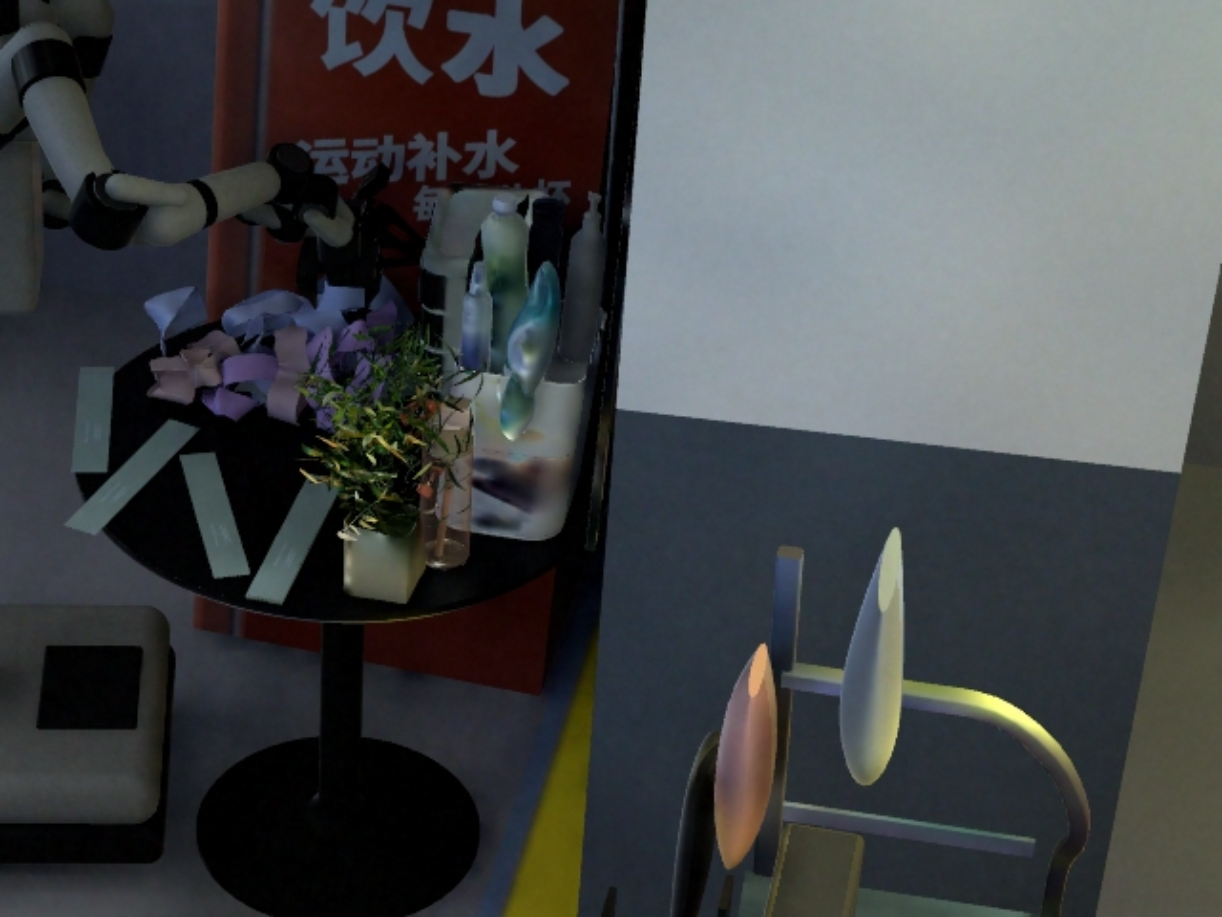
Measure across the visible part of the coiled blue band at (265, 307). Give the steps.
Actual size ≈ 12.1 cm
Opposite edges: (223, 326), (297, 294)
Size in the image = √((297 - 223)² + (326 - 294)²) = 81 px
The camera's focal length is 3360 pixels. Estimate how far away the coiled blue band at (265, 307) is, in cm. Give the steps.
Depth = focal length × actual size / size in the image = 3360 × 12.1 / 81 = 501.9 cm
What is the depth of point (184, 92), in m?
6.194
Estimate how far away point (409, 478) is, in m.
4.768
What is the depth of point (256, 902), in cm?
506.1
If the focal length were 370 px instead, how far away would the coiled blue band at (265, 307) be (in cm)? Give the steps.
Depth = focal length × actual size / size in the image = 370 × 12.1 / 81 = 55.3 cm
